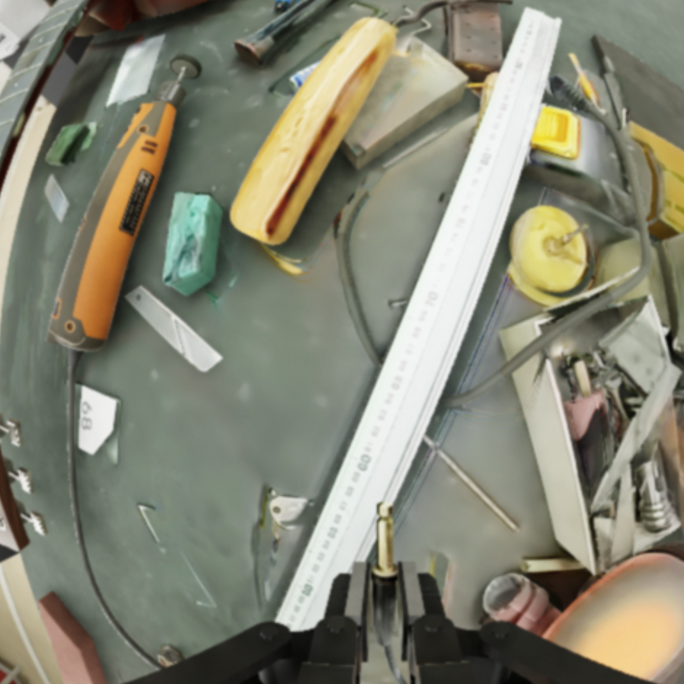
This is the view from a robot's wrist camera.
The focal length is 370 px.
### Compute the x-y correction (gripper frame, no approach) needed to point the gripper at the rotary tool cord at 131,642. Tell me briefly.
You'd move 17.4 cm left and 11.6 cm down.

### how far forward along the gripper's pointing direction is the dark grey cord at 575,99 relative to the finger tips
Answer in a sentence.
The axial distance from the jaws to the dark grey cord at 575,99 is 7.4 cm.

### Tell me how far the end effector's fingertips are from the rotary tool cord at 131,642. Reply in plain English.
Distance from the fingertips to the rotary tool cord at 131,642: 21.3 cm.

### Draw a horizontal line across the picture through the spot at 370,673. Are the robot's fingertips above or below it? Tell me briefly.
In the picture, the robot's fingertips are above the spot at 370,673.

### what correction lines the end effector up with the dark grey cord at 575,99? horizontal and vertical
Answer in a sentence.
Before approaching the dark grey cord at 575,99, the arm must first move 14.1 cm right and 27.2 cm up.

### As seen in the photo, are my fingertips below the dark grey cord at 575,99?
Yes.

